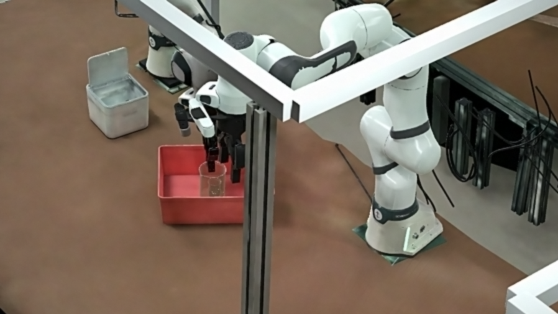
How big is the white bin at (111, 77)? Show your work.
Real size: about 24.9 cm
Opposite edges: (103, 53), (128, 134)
Size in the image = sqrt((128 - 103)^2 + (134 - 53)^2) = 85 px
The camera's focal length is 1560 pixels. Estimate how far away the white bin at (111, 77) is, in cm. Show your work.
Depth = focal length * real size / size in the image = 1560 * 24.9 / 85 = 457.0 cm
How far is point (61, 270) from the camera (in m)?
4.185
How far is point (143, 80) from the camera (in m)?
4.893
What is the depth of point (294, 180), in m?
4.531
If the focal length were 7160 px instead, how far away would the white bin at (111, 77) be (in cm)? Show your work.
Depth = focal length * real size / size in the image = 7160 * 24.9 / 85 = 2097.5 cm
